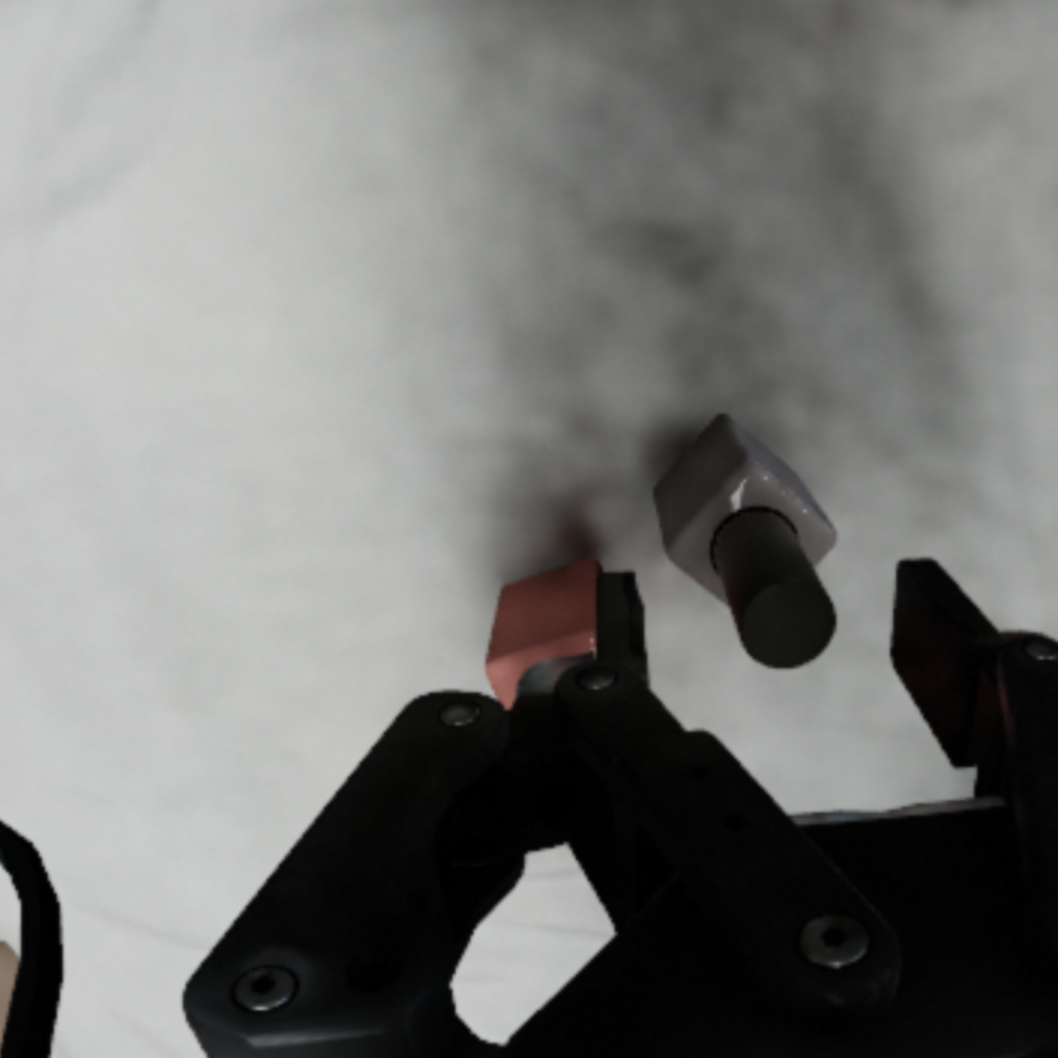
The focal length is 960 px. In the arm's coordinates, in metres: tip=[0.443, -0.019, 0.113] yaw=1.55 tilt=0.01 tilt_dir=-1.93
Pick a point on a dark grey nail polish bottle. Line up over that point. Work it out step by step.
Dark grey nail polish bottle: pixel (690, 529)
Spot straight below the gripper: (751, 572)
Gap right in the image ≈ -0.011 m
Gap up in the image ≈ 0.008 m
Image right, in the arm's axes = (cos(yaw), sin(yaw)) = (cos(1.55), sin(1.55)) = (0.021, 1.000)
Image up, in the arm's axes = (-sin(yaw), cos(yaw)) = (-1.000, 0.021)
Move = gap right · image right + gap up · image up = -0.011 · (0.021, 1.000) + 0.008 · (-1.000, 0.021) = (-0.008, -0.011) m
Target = tip + move = (0.443, -0.019) + (-0.008, -0.011) = (0.435, -0.030) m
Distance to move = √((-0.008)² + (-0.011)²) = 0.014 m
Already lined up (within 0.02 m)? 0.014 < 0.02, so yes
